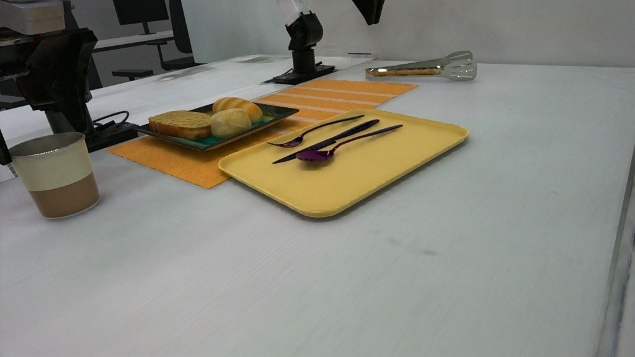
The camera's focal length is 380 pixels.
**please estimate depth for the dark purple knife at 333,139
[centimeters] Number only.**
57.1

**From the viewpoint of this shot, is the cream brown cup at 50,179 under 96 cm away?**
Yes

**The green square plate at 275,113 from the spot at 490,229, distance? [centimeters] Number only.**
44.4

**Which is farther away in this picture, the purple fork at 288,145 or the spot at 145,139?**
spot at 145,139

